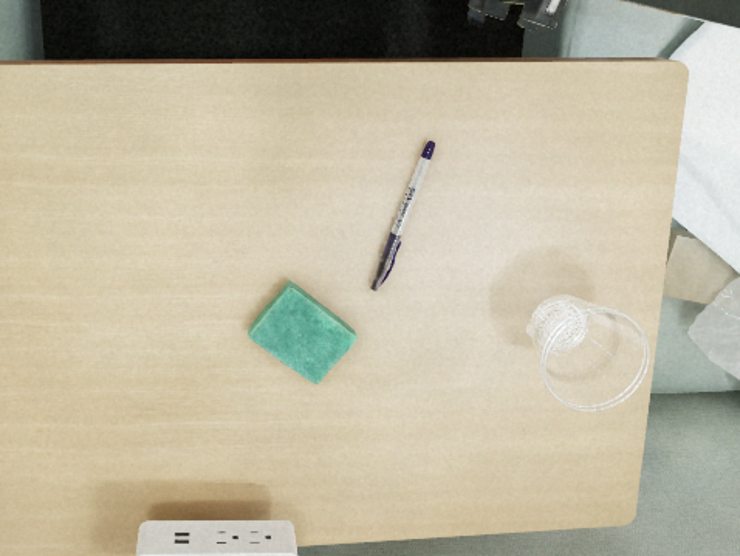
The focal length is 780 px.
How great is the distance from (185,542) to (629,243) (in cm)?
48.4

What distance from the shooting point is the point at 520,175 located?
72.0 centimetres

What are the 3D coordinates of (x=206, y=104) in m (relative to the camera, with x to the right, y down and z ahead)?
(-0.139, -0.148, 0.641)

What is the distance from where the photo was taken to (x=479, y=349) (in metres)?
0.778

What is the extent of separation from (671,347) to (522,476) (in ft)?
1.484

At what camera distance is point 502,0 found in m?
0.541

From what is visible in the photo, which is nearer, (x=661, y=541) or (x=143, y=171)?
(x=143, y=171)

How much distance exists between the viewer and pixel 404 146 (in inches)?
27.10

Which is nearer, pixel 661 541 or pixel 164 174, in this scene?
pixel 164 174

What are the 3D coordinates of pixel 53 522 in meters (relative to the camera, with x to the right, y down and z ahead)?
(-0.302, 0.228, 0.762)

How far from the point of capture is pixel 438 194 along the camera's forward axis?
2.335 ft

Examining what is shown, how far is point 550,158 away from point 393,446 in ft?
1.030

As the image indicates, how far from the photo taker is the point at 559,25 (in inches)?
38.89

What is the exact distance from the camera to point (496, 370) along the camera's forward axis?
79.1cm

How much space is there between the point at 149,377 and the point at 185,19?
0.795 metres

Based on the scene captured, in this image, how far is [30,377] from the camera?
27.66 inches
